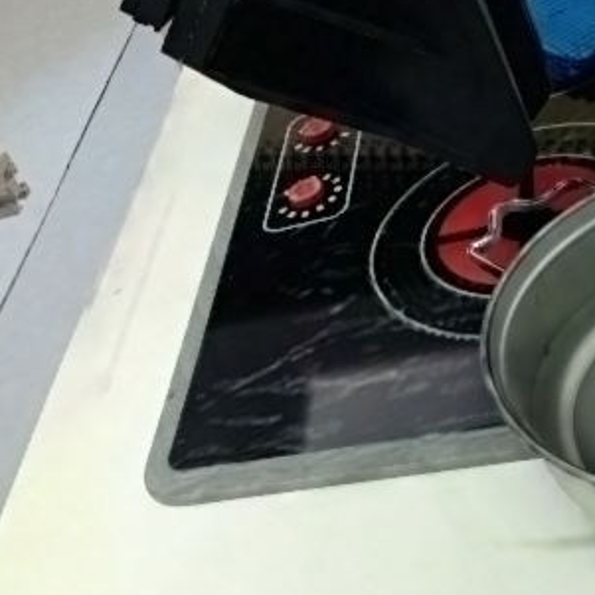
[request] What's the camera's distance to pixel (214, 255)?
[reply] 390 mm
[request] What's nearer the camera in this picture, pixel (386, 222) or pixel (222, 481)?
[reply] Pixel (222, 481)
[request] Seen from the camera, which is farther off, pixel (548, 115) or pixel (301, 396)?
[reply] Pixel (548, 115)
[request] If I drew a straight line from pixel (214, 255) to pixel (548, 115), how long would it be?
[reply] 114 mm
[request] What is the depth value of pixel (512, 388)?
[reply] 265 mm
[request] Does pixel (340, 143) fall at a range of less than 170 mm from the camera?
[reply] No
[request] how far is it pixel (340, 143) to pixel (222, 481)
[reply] 147 mm
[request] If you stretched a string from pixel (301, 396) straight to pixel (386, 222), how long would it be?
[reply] 71 mm
